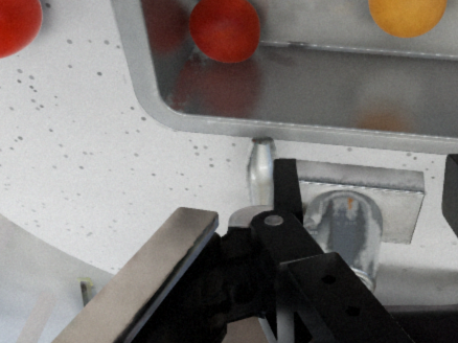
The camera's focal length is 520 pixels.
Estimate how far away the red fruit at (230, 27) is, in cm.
30.8
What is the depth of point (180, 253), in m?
0.101
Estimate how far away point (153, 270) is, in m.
0.096
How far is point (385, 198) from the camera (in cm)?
30.5
